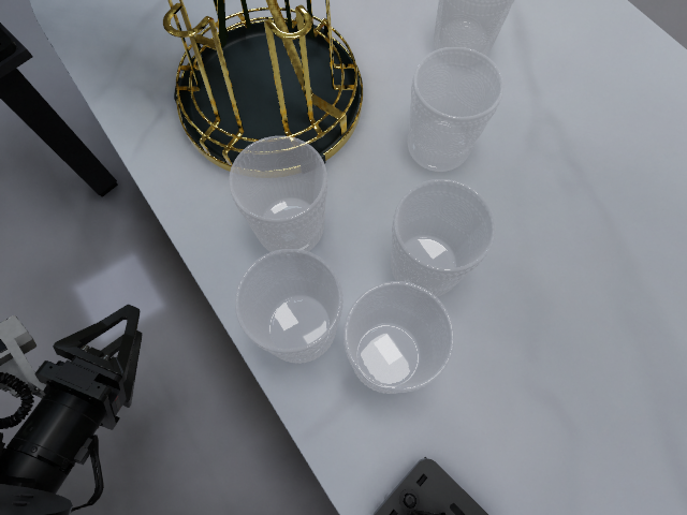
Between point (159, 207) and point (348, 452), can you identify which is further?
point (159, 207)

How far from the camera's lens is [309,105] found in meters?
0.46

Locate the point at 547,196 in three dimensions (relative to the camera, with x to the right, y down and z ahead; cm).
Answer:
(20.8, -6.2, 49.0)

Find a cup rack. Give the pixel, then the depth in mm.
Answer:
(315, 97), 484 mm

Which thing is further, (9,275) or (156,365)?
(9,275)

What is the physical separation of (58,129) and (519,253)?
69.4 centimetres

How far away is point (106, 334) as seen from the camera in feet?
2.70

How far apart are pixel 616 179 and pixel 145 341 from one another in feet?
2.40

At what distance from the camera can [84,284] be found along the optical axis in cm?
85.3

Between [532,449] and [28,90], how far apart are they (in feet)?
2.48

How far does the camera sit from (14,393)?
1.469 ft

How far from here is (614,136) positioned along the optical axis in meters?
0.52

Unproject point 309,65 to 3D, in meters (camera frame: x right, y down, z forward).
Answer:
(-0.038, -0.217, 0.545)

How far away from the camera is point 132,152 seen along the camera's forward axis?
50.9 centimetres

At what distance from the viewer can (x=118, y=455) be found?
2.477 feet

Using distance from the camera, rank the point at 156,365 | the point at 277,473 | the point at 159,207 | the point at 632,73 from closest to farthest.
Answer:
the point at 159,207 → the point at 632,73 → the point at 277,473 → the point at 156,365

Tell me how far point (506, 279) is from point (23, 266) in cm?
83.5

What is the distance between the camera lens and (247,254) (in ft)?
1.54

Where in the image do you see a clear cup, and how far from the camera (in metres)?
(286,288), 0.422 metres
